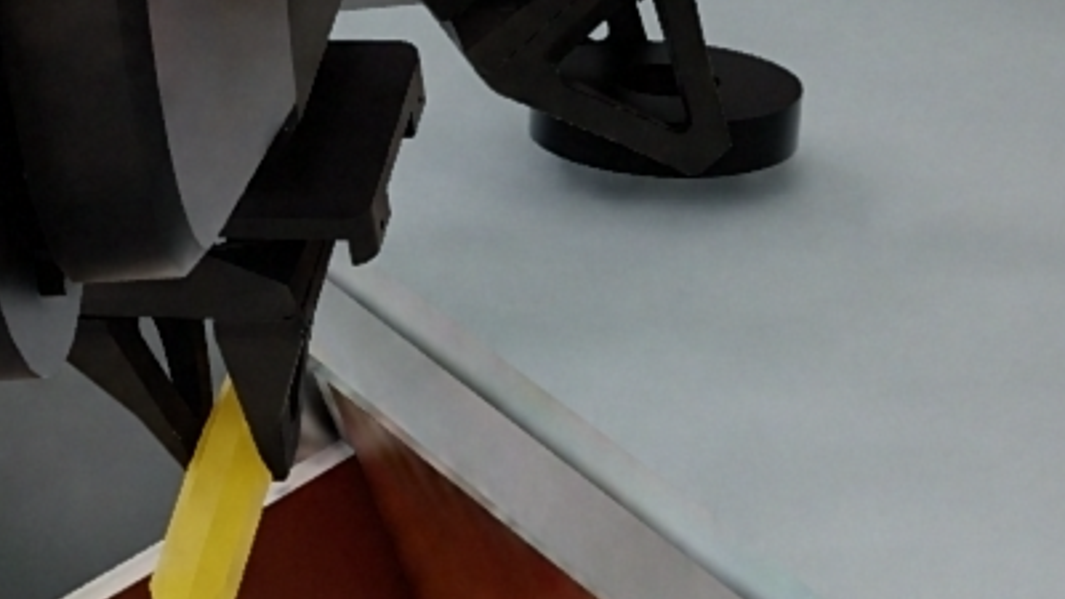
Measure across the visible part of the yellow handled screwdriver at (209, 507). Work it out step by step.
Physical size ~ 2.0 cm
Opposite edges: (178, 497), (258, 524)
Apparent size = sqrt((258 - 178)**2 + (524 - 497)**2) = 84 px
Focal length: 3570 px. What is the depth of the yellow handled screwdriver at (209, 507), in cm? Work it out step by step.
Distance from the camera = focal length * physical size / apparent size = 3570 * 2.0 / 84 = 85.0 cm
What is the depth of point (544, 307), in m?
0.958
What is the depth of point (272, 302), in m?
0.779
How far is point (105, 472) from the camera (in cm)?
157.4
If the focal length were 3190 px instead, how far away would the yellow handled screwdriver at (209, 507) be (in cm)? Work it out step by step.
Distance from the camera = focal length * physical size / apparent size = 3190 * 2.0 / 84 = 76.0 cm
